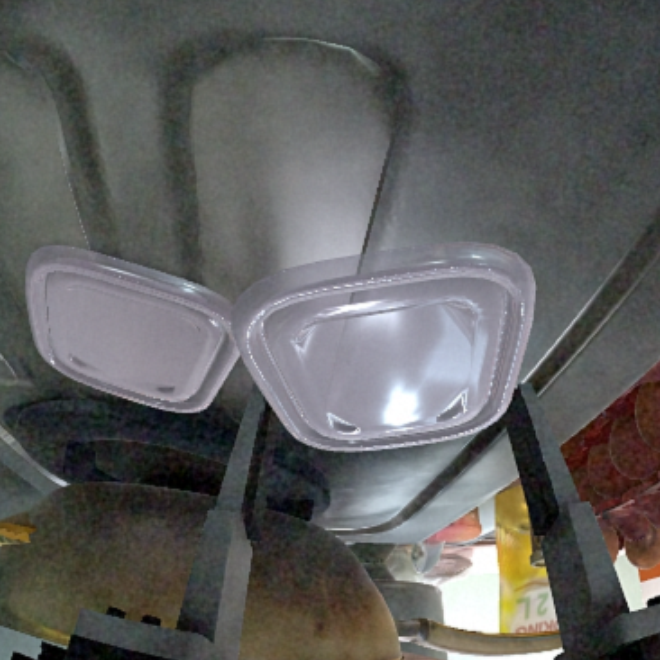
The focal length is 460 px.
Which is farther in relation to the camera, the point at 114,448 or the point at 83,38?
the point at 114,448

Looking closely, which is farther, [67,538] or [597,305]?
[67,538]

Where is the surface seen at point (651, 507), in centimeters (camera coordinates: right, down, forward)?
(23.1, 13.1, 25.5)

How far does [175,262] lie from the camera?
0.122 metres

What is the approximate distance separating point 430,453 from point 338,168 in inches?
6.70

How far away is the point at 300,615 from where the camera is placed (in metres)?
0.172

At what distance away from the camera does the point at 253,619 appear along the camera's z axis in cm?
15.9

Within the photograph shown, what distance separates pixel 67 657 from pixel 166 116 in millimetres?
111

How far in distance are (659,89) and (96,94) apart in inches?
4.76

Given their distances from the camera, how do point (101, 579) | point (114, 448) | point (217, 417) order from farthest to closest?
point (114, 448) → point (217, 417) → point (101, 579)

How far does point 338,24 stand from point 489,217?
0.190ft

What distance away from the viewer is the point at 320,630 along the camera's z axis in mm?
172

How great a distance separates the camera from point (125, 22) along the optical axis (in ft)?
0.224

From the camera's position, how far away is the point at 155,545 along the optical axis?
0.556 ft

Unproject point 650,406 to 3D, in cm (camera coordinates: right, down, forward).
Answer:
(19.4, 4.8, 22.7)

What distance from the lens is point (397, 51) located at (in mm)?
73

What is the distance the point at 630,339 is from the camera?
0.132 metres
